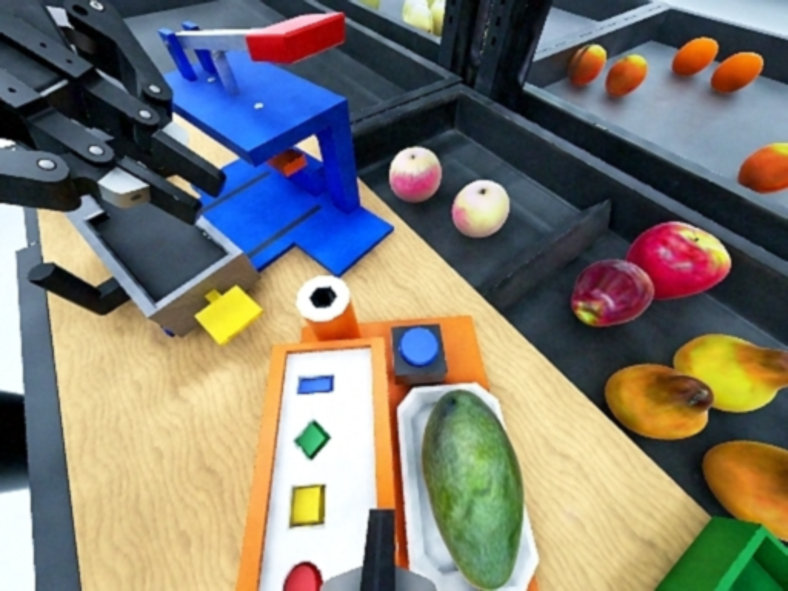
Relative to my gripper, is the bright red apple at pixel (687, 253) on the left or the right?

right

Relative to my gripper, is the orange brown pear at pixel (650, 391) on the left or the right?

right

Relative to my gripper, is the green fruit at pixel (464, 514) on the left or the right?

right

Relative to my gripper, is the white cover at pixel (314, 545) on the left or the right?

left

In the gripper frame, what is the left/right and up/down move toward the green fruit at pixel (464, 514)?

right: 0.042 m; down: 0.017 m

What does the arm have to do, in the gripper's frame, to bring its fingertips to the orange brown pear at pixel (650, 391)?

right: 0.245 m; up: 0.010 m; forward: 0.145 m

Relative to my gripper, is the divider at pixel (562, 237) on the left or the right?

right

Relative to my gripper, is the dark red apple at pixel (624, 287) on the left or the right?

right

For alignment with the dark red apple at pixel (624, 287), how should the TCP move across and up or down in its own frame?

right: 0.261 m; up: 0.110 m

